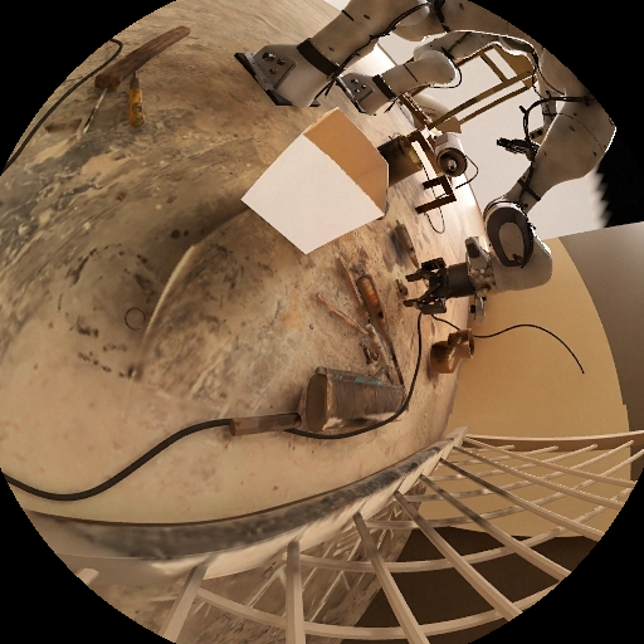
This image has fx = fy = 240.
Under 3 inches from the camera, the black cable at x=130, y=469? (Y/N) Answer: N.
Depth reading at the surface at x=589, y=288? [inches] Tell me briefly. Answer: Looks like 25.6 inches.
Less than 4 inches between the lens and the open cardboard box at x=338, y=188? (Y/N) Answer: N.
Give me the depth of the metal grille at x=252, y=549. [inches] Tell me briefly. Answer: Somewhere near 5.4 inches.
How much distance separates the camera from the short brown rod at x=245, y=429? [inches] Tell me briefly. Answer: Roughly 9.6 inches from the viewpoint.
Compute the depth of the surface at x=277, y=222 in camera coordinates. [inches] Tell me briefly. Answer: The camera is 12.7 inches from the surface at x=277, y=222.
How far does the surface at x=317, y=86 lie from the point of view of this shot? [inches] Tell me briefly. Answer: The surface at x=317, y=86 sits about 13.8 inches away.
